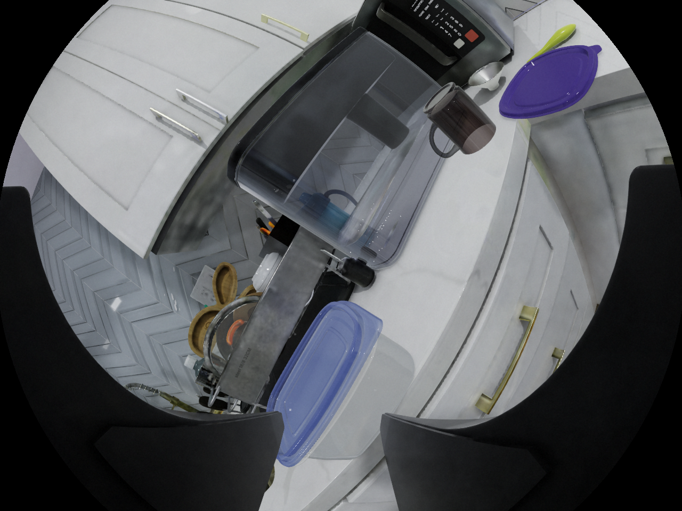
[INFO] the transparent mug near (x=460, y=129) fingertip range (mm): 341
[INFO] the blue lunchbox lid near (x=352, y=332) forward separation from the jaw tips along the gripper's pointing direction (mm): 92
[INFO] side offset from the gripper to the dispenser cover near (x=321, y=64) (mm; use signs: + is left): 25
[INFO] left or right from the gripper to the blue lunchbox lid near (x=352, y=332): right
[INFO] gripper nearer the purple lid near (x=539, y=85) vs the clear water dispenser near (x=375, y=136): clear water dispenser
